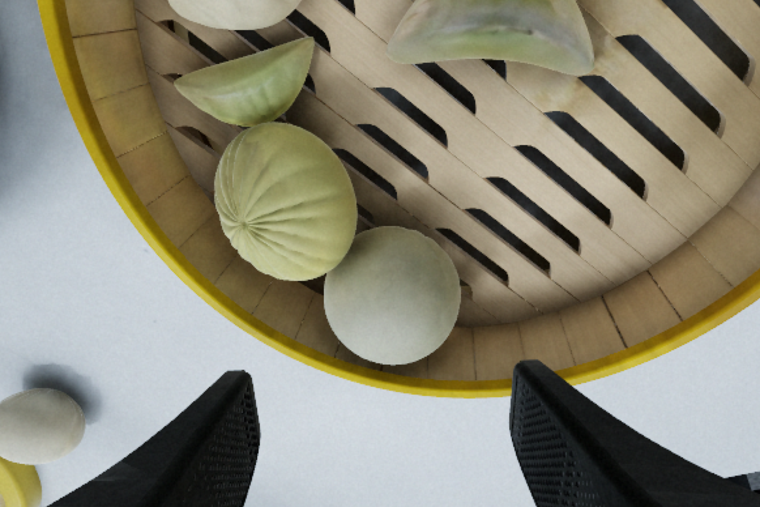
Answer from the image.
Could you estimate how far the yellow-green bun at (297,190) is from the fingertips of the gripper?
6.5 cm.
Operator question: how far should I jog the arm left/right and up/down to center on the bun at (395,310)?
Shift it 0.5 cm right and 0.4 cm up.
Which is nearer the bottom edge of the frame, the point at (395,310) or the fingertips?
The fingertips are closer to the bottom edge than the point at (395,310).
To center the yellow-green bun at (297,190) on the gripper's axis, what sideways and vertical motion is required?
Move the gripper 2.5 cm left and 4.3 cm up.
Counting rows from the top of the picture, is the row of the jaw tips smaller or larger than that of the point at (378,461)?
The row number is smaller for the jaw tips.
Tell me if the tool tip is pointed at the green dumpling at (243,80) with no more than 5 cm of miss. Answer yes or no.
no
